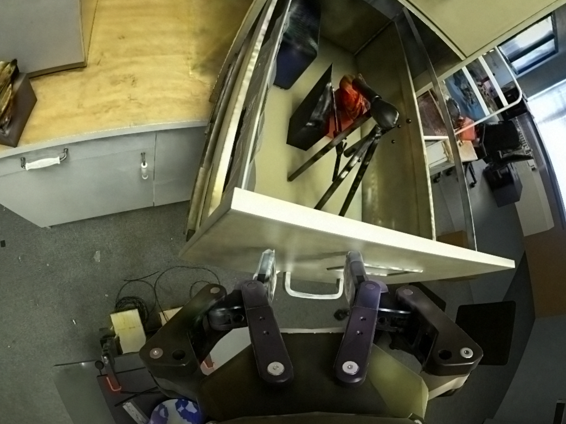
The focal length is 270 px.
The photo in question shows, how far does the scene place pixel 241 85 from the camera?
27.6 centimetres

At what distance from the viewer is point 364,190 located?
549 mm

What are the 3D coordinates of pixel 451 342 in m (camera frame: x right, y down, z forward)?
(0.067, 0.055, 0.086)

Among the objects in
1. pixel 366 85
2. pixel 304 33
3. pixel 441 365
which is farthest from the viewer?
pixel 304 33

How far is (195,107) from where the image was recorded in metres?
0.58

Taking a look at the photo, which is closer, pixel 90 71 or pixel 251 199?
pixel 251 199

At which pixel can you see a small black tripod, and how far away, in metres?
(388, 111), 0.281 metres

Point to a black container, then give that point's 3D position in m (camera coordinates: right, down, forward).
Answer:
[317, 104], at (0.055, -0.176, 0.415)

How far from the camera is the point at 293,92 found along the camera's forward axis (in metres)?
0.54

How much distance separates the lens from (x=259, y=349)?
3.58 inches

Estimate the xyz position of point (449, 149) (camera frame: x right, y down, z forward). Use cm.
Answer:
(81.7, -30.1, 112.4)

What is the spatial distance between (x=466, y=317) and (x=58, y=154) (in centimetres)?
205.7

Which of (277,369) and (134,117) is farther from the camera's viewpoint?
(134,117)

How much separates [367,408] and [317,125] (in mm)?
424

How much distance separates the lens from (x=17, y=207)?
2.092 ft

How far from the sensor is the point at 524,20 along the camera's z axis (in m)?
0.23

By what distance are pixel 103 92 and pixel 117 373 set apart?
64.9 cm

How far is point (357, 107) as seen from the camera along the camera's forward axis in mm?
418

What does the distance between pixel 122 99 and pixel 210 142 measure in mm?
322
